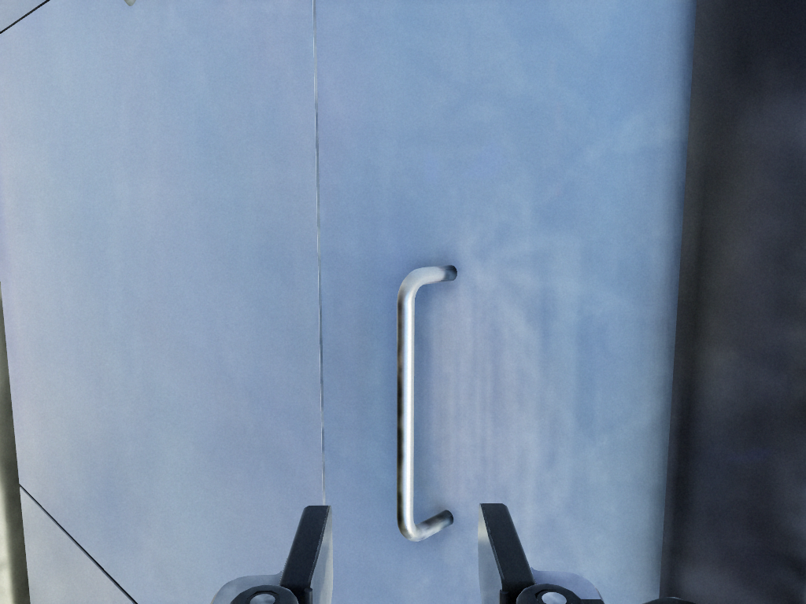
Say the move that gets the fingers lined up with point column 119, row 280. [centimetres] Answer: 21.1 centimetres to the left / 3.1 centimetres up
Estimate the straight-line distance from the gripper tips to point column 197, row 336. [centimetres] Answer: 27.6 centimetres
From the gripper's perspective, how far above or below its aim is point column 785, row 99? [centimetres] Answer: 10.7 centimetres up
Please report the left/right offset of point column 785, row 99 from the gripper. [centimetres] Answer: 9.2 centimetres to the right
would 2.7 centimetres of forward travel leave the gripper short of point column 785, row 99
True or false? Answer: false
